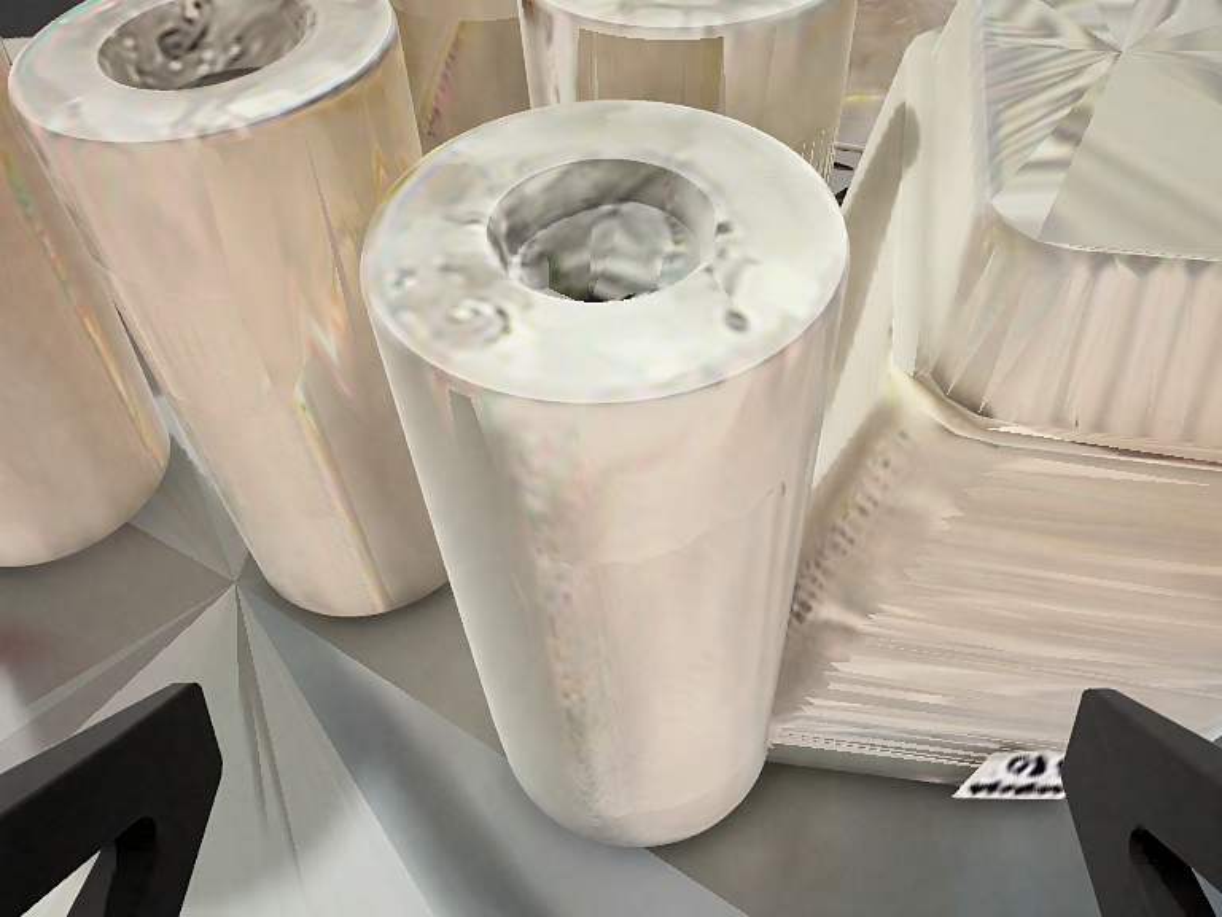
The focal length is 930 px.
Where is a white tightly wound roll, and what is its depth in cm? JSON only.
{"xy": [579, 330], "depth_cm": 15.6}
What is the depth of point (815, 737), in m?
0.29
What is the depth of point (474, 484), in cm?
17.2
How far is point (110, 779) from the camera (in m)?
0.09
